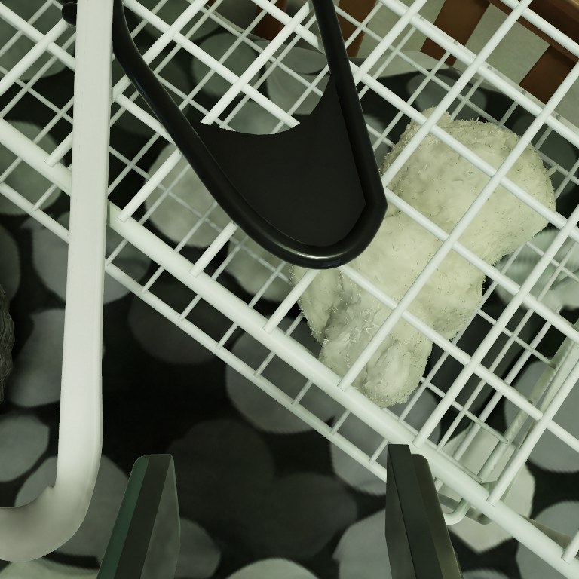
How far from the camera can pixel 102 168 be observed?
0.19 metres

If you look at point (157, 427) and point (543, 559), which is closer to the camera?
point (543, 559)

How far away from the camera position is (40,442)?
503 millimetres

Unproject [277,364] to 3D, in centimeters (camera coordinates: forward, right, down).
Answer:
(51.6, -0.9, 5.8)

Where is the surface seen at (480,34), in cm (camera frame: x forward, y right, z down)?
(160.5, 45.7, -61.0)

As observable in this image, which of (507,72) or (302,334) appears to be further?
(507,72)

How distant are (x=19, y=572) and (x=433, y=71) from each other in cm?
44.2

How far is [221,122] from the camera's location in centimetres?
40.8

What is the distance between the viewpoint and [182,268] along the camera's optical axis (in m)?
0.20

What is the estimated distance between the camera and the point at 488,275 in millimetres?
205

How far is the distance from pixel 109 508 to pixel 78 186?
1.223 ft

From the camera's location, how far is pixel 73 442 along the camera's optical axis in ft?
0.57

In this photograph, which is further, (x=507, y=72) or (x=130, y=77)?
(x=507, y=72)

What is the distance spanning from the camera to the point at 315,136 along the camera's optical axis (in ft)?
0.65

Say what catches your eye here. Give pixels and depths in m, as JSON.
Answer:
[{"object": "white wire rack", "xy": [124, 277], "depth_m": 0.387}, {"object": "white clothes hanger", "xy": [29, 527], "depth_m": 0.168}, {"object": "wire shelf", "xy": [560, 544], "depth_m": 0.260}, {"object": "black clothes hanger", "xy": [332, 214], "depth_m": 0.194}]

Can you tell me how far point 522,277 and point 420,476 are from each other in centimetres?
48.5

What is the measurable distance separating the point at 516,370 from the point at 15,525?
48.4 cm

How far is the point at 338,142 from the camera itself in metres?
0.20
